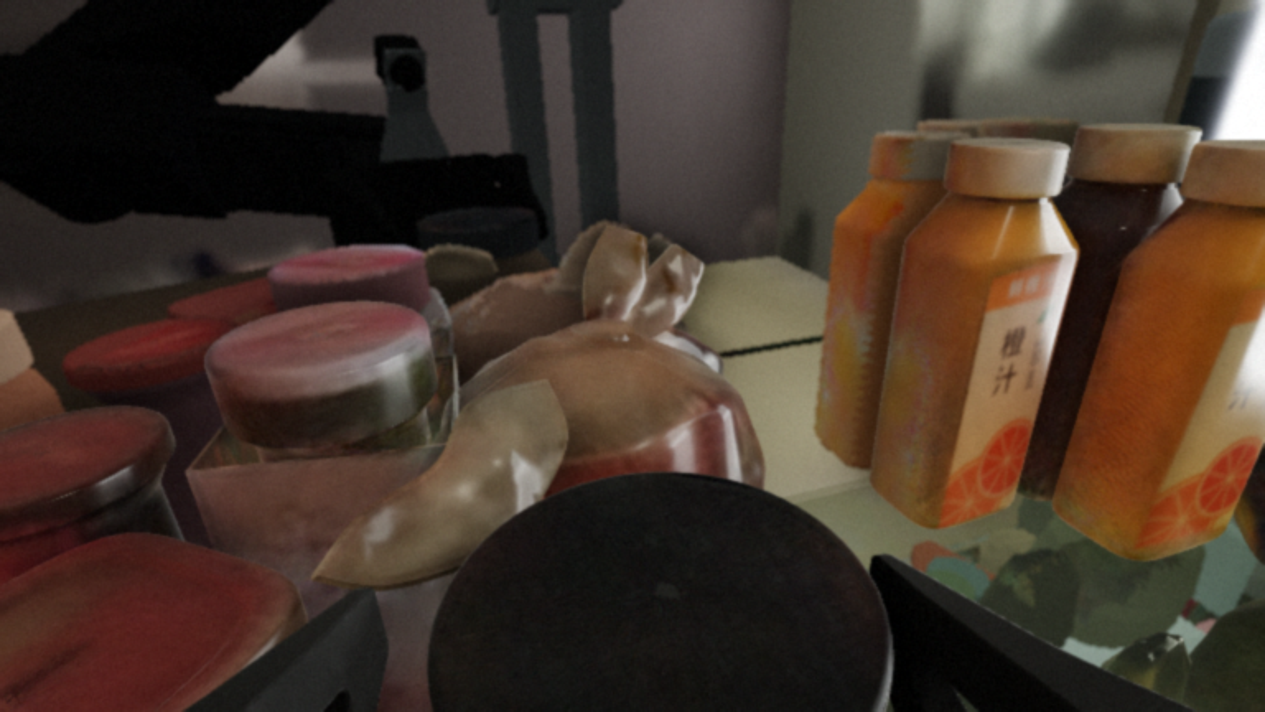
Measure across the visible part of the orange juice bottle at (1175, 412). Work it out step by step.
Actual span ≈ 14.0 cm
Edge pixels: (1131, 559), (1237, 206)
Span in pixels = √((1237 - 1131)² + (559 - 206)²) = 369 px
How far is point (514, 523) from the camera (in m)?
0.110
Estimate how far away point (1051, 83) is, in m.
0.262
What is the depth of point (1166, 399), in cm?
23.2
